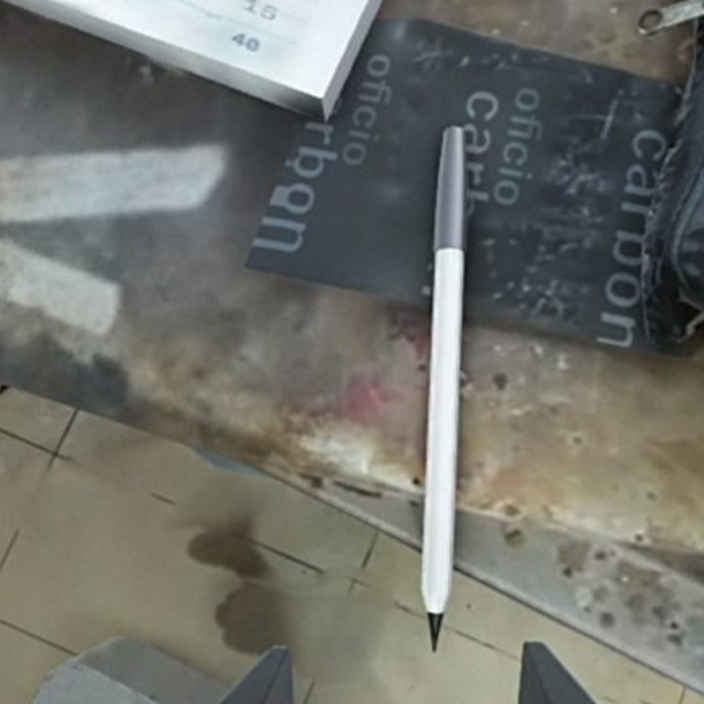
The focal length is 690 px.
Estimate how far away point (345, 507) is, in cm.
24.3
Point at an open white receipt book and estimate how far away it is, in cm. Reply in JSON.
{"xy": [240, 15], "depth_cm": 26.1}
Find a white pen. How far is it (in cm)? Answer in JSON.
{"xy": [445, 413], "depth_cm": 23.7}
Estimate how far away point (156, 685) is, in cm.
111.2
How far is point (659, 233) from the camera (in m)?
0.234
